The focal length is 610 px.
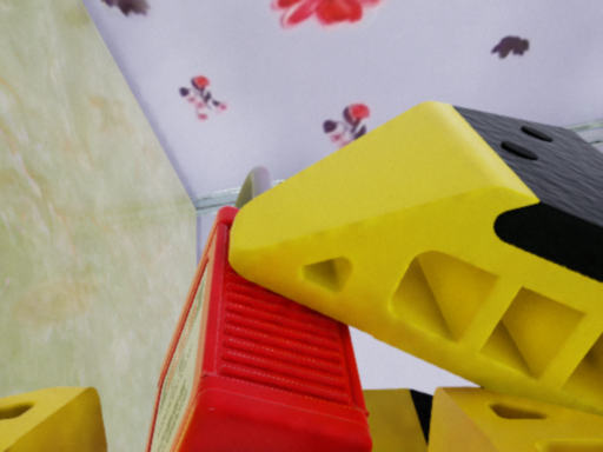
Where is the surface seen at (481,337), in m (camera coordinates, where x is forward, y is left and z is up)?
(0.077, -0.022, -0.014)

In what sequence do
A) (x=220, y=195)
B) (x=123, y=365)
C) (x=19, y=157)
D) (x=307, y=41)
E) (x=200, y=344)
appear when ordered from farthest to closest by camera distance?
(x=220, y=195) → (x=307, y=41) → (x=123, y=365) → (x=19, y=157) → (x=200, y=344)

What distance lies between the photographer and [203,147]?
762 millimetres

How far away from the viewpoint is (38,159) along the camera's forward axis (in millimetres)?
405

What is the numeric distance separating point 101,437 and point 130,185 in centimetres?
50.6

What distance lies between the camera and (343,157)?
0.306 ft

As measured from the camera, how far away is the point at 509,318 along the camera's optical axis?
86 millimetres

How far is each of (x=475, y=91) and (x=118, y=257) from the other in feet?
1.53

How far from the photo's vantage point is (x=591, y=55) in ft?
2.34

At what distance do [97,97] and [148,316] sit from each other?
19.9 centimetres

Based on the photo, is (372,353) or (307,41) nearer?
(307,41)

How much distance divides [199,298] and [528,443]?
0.163 ft

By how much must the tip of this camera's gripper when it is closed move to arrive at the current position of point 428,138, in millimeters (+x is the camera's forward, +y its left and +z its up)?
(1, -23, 40)

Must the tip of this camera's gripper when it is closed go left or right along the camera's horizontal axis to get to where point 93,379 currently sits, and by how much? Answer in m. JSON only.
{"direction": "left", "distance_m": 0.141}

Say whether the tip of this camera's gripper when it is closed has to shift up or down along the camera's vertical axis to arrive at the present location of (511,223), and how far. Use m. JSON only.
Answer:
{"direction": "up", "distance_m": 0.028}

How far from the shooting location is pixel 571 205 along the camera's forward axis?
72mm

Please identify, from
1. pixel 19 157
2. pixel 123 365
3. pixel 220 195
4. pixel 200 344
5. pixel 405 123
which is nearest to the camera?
pixel 200 344

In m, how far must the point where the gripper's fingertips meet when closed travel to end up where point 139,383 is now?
0.46

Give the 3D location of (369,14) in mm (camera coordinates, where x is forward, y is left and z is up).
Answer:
(625, -69, 216)

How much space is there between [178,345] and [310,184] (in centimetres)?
3.5

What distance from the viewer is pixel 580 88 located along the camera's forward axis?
0.76 meters

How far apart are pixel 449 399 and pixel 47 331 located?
1.161ft

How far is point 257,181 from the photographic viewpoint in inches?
4.85

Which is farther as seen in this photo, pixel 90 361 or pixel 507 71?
pixel 507 71

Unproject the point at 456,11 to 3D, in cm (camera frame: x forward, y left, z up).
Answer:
(63.5, -16.1, 22.3)

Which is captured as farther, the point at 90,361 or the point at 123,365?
the point at 123,365

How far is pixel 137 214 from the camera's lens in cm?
57.4
